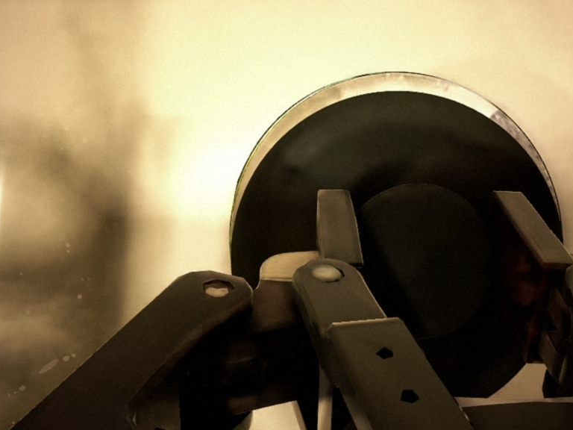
z offset the spot at x=107, y=247 from the spot at x=406, y=374 (mm):
155
range to the spot at x=326, y=204 (mm):
157
line length the spot at x=476, y=240 to the spot at x=326, y=204 (mm):
36
front-most of the spot at x=476, y=240, the spot at x=0, y=378:
spot at x=476, y=240
